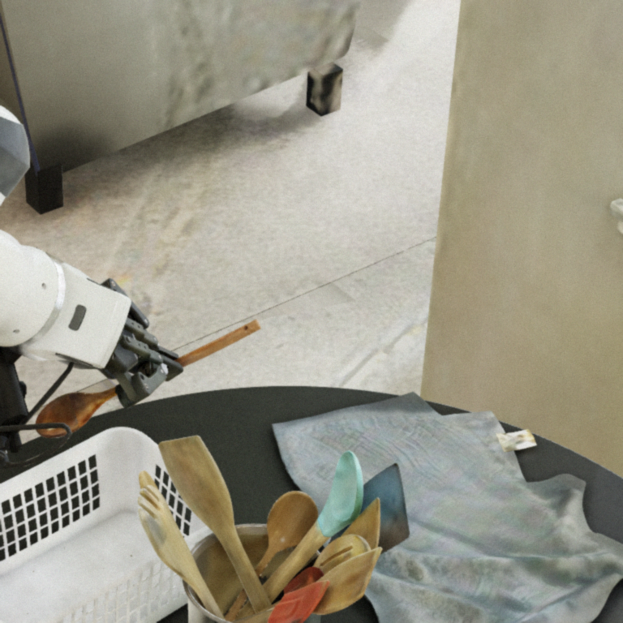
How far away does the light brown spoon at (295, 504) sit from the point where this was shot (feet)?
5.7
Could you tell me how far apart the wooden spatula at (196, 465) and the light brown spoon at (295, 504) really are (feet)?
0.4
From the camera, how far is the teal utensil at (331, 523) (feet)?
5.6
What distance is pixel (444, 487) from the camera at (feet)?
6.7
